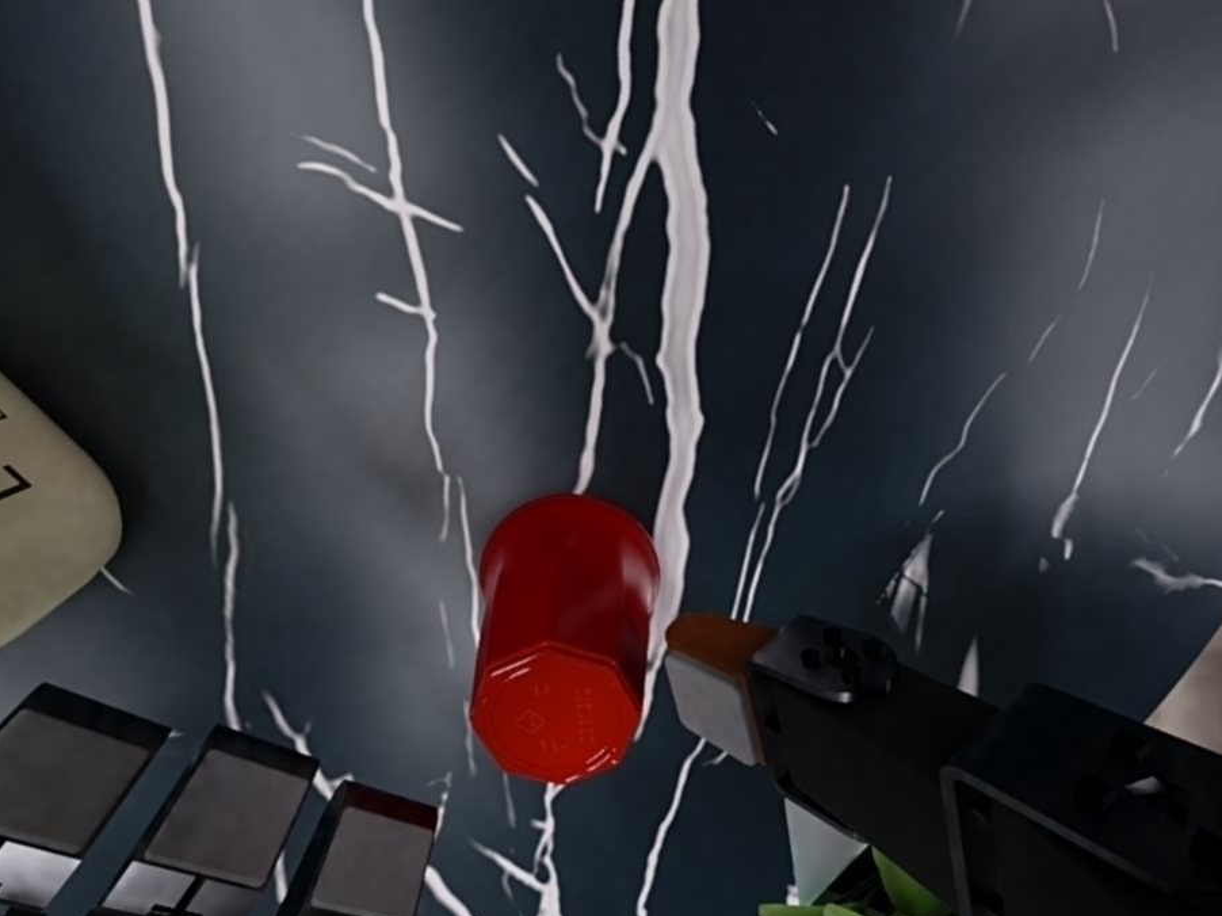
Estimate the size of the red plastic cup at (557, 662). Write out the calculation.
Real size ≈ 9.5 cm
Opposite edges: (542, 780), (580, 494)
Size in the image = √((580 - 542)² + (780 - 494)²) = 289 px
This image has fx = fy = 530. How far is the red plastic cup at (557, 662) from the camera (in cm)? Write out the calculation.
Depth = focal length × real size / size in the image = 530 × 9.5 / 289 = 17.4 cm
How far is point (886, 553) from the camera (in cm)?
21.9
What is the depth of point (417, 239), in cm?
18.0
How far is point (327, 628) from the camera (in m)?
0.228
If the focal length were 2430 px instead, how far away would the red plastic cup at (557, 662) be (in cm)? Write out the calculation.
Depth = focal length × real size / size in the image = 2430 × 9.5 / 289 = 79.9 cm
